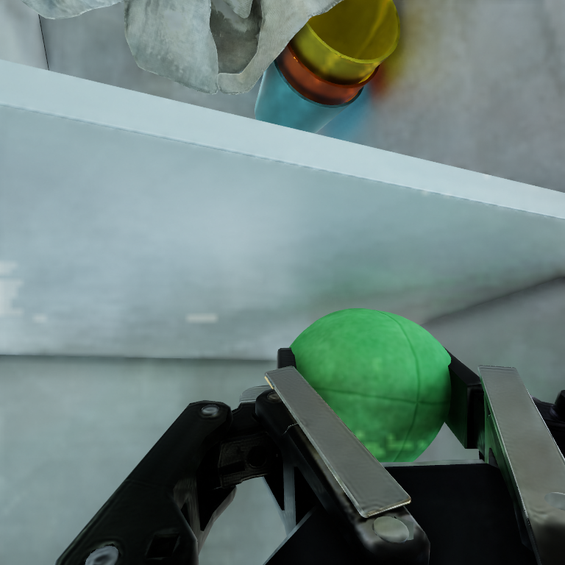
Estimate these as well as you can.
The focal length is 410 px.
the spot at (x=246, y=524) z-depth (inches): 12.1
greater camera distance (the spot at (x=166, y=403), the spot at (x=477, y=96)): spot at (x=166, y=403)
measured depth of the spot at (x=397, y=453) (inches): 5.4
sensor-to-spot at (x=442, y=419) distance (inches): 5.6
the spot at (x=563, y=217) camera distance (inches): 4.4
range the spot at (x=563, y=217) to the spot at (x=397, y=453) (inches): 3.4
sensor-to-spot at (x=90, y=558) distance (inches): 2.7
